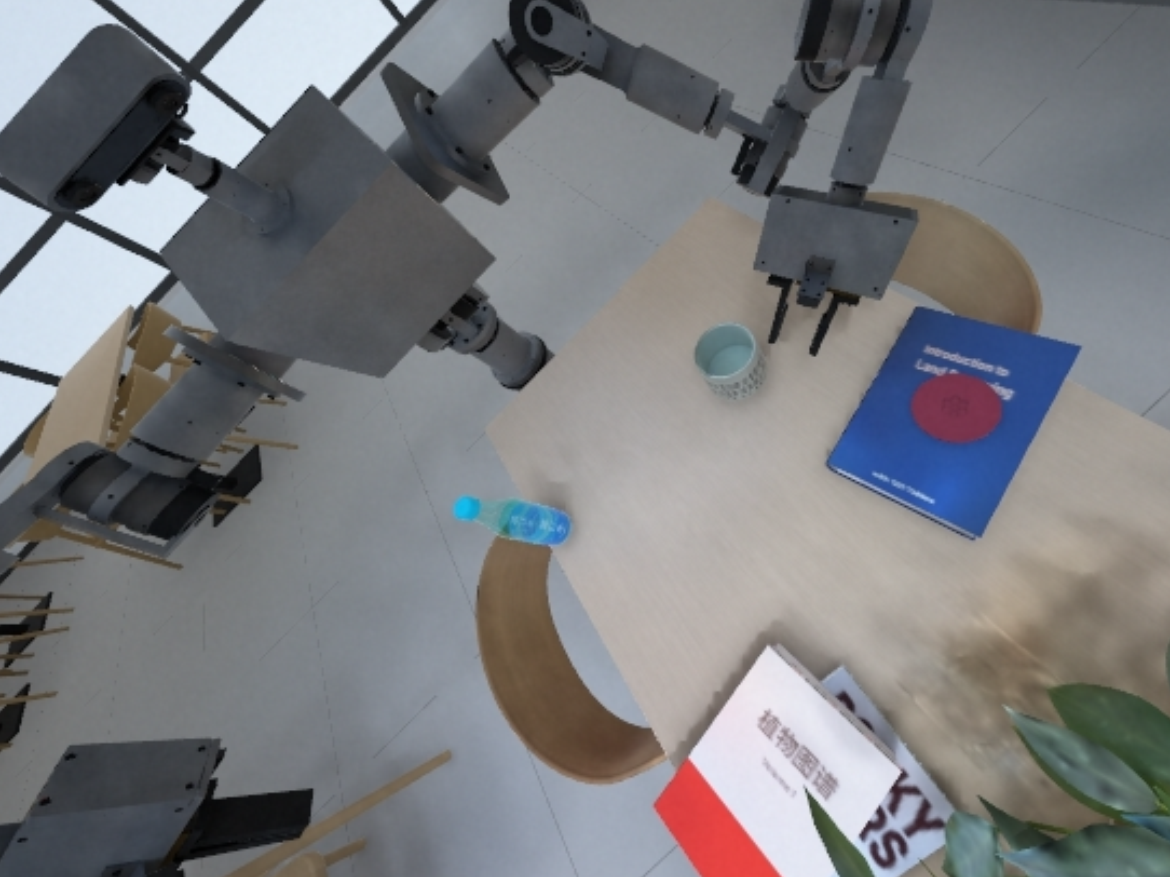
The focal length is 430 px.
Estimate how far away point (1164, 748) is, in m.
0.256
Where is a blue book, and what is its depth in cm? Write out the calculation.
Position in the image: (894, 448)
Edge pixels: (900, 505), (996, 324)
Size in pixels = sqrt((996 - 900)^2 + (505 - 324)^2) = 205 px
True size: about 25.7 cm
Distance = focal length * true size / size in pixels = 430 * 25.7 / 205 = 53.9 cm
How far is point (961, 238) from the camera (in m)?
0.681
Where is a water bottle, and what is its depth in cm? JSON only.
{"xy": [506, 515], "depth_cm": 60.2}
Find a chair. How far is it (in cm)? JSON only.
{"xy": [525, 659], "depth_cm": 76.8}
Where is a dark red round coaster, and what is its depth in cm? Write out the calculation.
Position in the image: (974, 411)
Edge pixels: (956, 373), (956, 442)
Size in pixels = 442 - 373 = 69 px
True size: about 8.7 cm
Distance = focal length * true size / size in pixels = 430 * 8.7 / 69 = 54.2 cm
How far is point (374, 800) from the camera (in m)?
1.254
